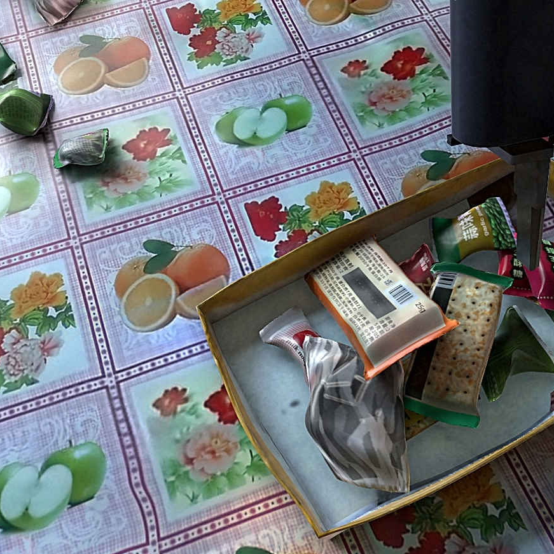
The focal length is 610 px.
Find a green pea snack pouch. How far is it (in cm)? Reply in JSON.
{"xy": [448, 245], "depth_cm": 47.6}
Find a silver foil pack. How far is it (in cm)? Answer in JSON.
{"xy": [341, 423], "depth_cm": 39.1}
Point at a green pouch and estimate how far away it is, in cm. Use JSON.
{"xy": [19, 107], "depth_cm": 53.2}
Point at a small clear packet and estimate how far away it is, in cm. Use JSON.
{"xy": [94, 154], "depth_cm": 51.6}
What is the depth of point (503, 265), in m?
0.460
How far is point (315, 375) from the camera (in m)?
0.414
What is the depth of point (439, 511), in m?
0.405
